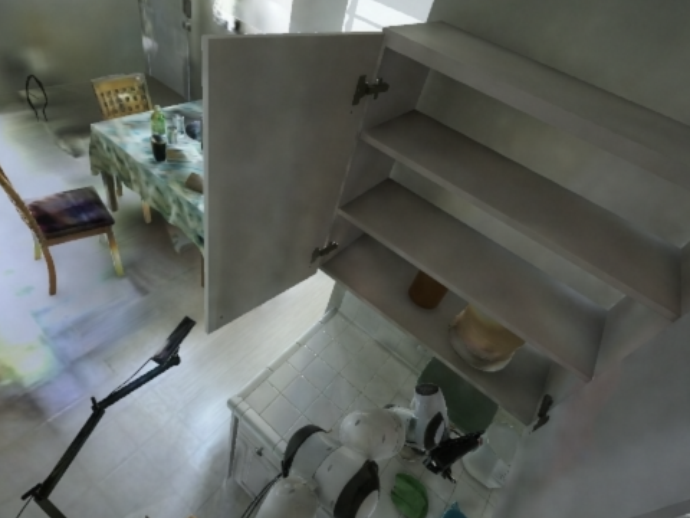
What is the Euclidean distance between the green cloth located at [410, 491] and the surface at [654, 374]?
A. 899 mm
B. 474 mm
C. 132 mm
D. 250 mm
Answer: A
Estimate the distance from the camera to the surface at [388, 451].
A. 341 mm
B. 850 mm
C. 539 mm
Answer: B
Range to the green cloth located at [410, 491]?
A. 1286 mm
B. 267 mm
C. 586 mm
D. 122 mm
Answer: A
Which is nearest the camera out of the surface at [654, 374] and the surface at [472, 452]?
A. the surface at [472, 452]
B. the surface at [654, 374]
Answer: B
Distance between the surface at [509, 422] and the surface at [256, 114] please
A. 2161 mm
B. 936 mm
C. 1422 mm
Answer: C
